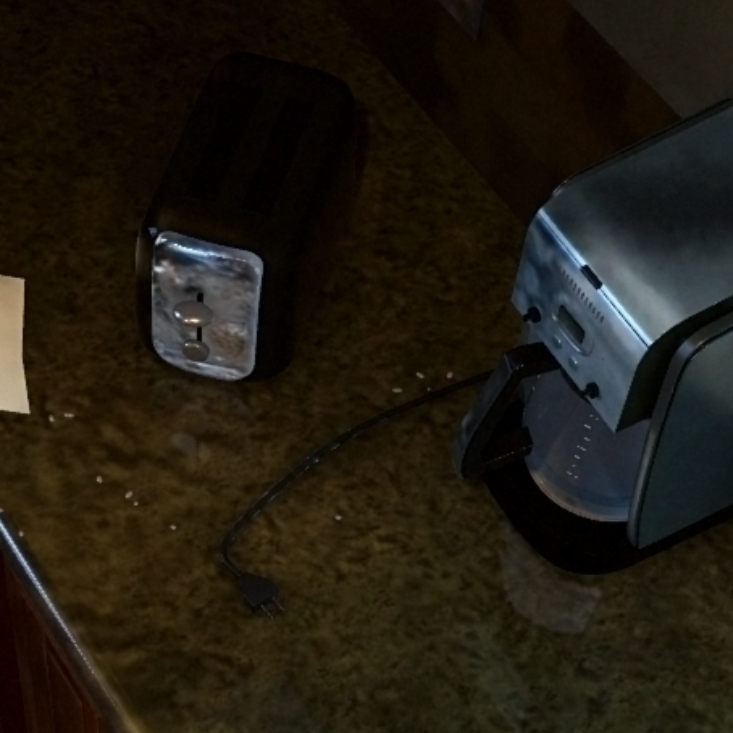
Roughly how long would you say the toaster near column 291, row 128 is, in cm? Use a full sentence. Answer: The longest measurement of the toaster near column 291, row 128 is around 31 cm.
